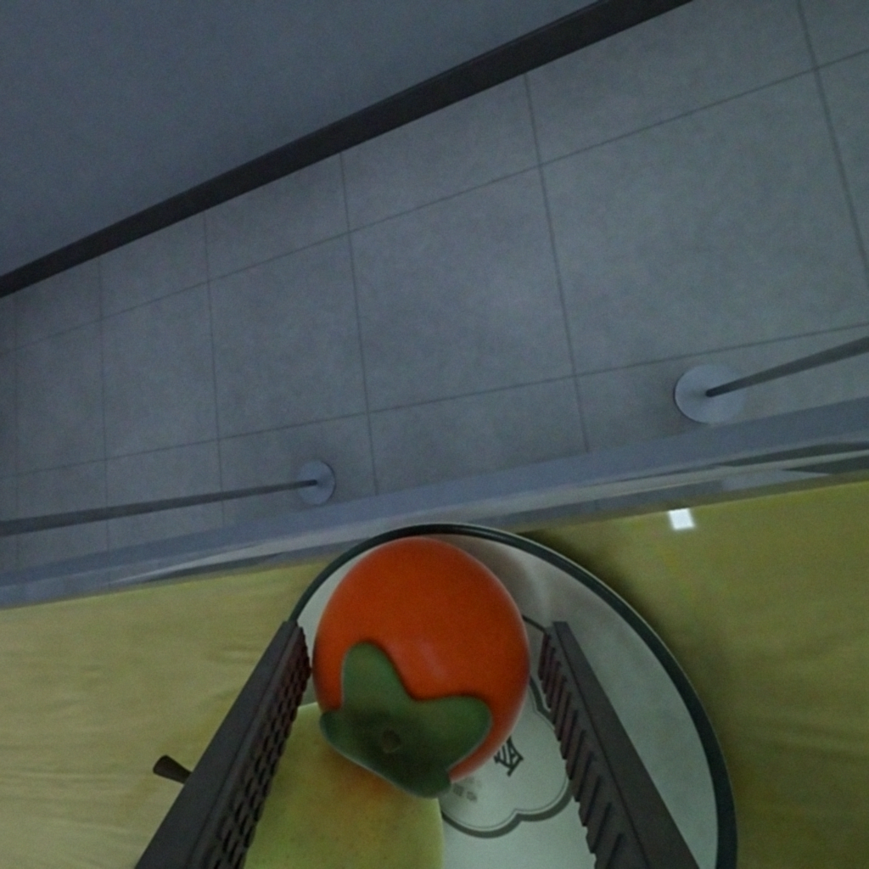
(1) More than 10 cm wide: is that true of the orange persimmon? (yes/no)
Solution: No.
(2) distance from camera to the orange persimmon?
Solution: 8.5 cm.
